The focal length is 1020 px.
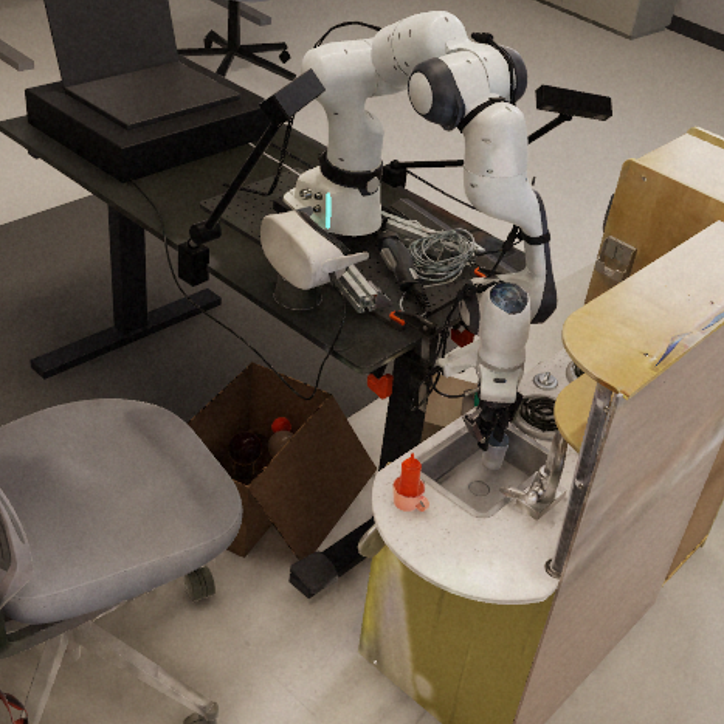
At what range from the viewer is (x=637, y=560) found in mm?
2026

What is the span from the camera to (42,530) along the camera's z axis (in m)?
1.776

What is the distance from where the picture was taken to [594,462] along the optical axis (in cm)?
156.7

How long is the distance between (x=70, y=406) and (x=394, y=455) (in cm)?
70.5

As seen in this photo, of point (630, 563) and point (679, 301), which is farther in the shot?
point (630, 563)

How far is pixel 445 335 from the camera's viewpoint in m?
1.838

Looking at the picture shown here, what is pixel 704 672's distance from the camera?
2.253 m

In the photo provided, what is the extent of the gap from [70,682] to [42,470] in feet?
1.617

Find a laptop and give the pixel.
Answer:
[123, 81]

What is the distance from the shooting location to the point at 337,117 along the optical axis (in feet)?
6.451

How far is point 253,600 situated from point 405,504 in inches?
26.85

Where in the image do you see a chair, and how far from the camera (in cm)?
(137, 526), 180.3 cm

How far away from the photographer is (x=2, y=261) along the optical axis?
324.7 cm

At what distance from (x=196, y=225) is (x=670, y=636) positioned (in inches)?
56.73

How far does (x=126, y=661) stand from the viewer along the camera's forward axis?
6.483ft

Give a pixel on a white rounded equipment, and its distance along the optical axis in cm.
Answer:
(290,241), 188.4 cm

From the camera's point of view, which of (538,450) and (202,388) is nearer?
(538,450)

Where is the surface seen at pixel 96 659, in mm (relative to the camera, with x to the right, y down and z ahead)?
(-539, 608, 2147)

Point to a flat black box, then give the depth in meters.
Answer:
(53, 112), 2.387 meters

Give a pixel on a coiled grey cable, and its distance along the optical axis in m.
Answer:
(465, 248), 2.114 m

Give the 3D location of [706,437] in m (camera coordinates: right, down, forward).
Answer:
(0.677, 0.150, 1.953)

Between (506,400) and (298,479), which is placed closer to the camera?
(506,400)
